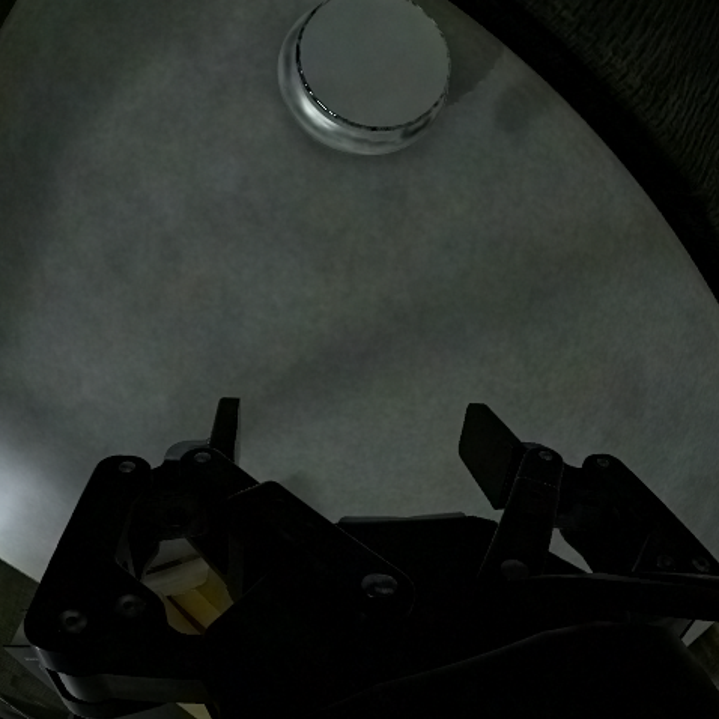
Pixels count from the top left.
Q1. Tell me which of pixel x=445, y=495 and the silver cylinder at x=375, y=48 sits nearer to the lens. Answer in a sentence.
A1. The silver cylinder at x=375, y=48 is the nearer one.

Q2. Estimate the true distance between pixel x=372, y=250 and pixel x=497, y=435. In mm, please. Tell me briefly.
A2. Estimated: 141 mm.

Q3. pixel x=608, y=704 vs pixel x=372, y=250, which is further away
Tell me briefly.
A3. Pixel x=372, y=250, by depth.

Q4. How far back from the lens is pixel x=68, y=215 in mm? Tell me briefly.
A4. Looks like 215 mm.

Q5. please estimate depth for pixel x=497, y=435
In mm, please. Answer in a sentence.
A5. That's 142 mm.

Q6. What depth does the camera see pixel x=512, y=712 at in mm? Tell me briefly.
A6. Estimated at 32 mm.

